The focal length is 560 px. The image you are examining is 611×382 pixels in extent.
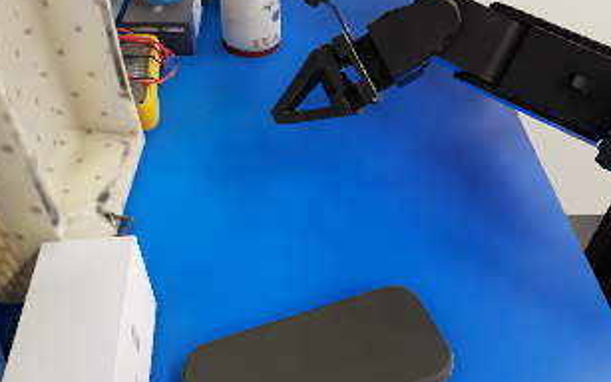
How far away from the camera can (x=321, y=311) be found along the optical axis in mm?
473

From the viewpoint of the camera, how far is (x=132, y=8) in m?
0.819

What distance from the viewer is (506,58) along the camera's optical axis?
516mm

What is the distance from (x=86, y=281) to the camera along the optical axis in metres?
0.412

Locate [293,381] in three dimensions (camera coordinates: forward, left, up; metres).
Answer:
(0.426, 0.009, -0.147)

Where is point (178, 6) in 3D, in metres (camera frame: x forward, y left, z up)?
(0.827, 0.178, 0.259)

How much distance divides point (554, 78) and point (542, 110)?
29mm

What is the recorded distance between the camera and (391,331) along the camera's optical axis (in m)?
0.457

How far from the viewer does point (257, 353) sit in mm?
444

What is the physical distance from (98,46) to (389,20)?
29.3 cm

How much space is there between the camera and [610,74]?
0.469 metres

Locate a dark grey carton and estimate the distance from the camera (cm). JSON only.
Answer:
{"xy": [154, 20], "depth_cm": 79.4}

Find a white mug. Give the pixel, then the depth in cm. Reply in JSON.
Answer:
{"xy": [249, 12], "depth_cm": 78.8}

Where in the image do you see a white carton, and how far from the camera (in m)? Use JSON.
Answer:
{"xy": [58, 347], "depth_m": 0.372}

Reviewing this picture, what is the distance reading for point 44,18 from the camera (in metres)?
0.568
